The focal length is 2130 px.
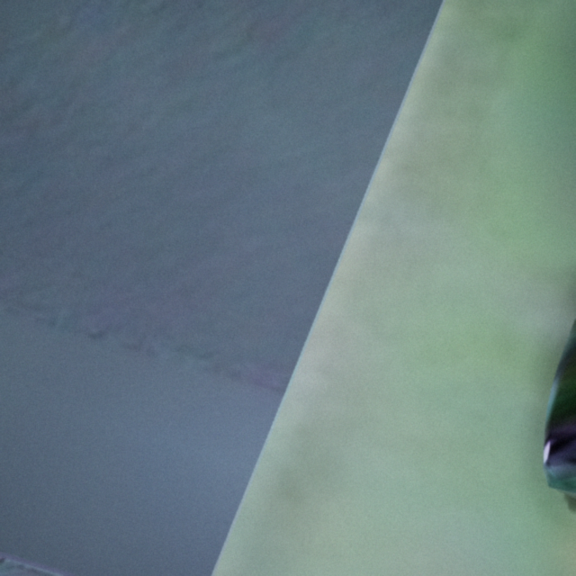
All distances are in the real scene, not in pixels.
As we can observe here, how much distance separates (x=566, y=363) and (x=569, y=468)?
2.7 centimetres

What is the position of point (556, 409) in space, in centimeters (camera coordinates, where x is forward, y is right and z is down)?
(46.1, 5.8, 2.6)

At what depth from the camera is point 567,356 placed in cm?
47.0

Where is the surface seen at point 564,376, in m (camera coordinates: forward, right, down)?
(0.466, 0.060, 0.019)

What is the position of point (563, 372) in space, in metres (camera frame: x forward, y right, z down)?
(0.467, 0.060, 0.018)

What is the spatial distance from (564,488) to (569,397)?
0.02m

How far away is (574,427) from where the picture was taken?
1.493 ft

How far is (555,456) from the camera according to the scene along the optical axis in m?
0.45

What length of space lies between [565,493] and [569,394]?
22mm

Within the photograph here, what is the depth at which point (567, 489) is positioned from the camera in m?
0.46

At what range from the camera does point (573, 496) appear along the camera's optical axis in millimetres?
460

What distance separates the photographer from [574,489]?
45.6cm

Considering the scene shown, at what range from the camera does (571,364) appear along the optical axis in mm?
466

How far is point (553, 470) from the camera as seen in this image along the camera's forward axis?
457 mm

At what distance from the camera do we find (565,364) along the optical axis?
46.9cm
